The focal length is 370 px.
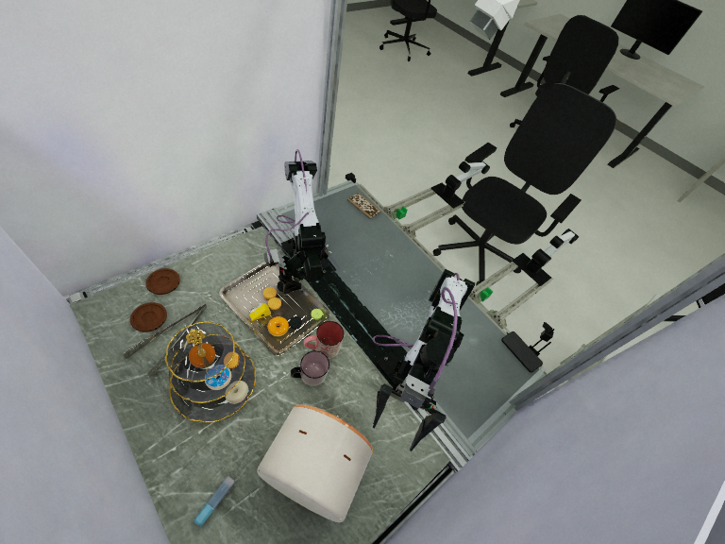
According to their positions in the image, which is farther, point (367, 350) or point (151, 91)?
point (367, 350)

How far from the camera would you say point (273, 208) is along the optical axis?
5.362 ft

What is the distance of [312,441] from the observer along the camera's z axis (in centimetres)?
87.0

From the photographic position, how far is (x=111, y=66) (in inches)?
36.02

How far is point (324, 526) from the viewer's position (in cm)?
98.4

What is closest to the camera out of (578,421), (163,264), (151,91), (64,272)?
(578,421)

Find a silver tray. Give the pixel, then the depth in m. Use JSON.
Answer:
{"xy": [249, 293], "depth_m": 1.357}

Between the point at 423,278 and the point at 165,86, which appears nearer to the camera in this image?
the point at 165,86

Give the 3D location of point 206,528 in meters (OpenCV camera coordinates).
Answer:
(-0.393, 0.645, 0.942)

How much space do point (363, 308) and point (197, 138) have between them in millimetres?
798

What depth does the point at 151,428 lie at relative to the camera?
1053 mm

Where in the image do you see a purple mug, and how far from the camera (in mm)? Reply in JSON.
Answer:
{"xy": [317, 362], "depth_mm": 1229}

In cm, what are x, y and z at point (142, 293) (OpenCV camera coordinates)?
(-76.0, 7.3, 129.0)

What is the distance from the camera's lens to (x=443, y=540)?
65.8cm

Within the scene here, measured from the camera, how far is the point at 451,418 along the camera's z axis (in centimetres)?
120.6

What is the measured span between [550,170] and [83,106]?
2.275m

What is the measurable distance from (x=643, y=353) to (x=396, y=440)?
69.8 centimetres

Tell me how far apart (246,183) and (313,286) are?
18.68 inches

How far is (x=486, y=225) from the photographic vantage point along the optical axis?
2247mm

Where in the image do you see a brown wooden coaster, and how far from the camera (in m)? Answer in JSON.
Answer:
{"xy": [152, 313], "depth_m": 1.252}
